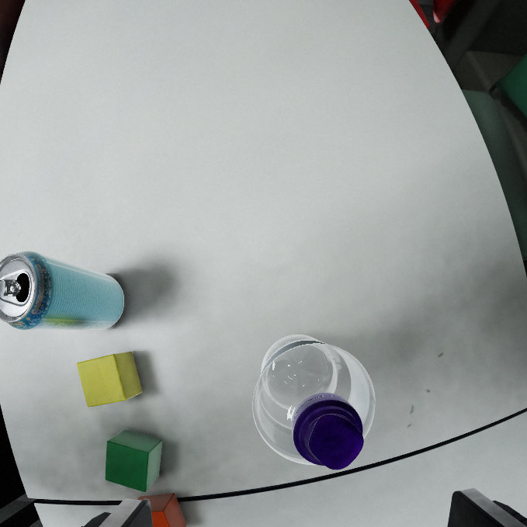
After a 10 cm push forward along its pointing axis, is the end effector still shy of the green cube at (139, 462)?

yes

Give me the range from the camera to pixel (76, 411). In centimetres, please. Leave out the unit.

37.9

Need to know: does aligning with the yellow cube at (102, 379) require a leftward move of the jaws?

yes

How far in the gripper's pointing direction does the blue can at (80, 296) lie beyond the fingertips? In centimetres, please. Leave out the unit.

18.1

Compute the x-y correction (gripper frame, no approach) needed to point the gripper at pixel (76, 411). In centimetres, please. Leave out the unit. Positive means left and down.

[25.3, 4.7]

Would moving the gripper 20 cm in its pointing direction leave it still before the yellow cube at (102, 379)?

yes

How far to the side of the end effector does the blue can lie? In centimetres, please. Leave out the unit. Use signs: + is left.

17.9

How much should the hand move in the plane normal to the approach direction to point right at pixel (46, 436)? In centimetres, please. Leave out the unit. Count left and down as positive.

[30.7, 8.9]

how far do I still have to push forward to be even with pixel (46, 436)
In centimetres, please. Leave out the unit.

29.2

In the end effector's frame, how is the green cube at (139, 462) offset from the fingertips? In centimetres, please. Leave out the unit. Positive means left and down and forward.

[14.8, 8.3, 24.0]

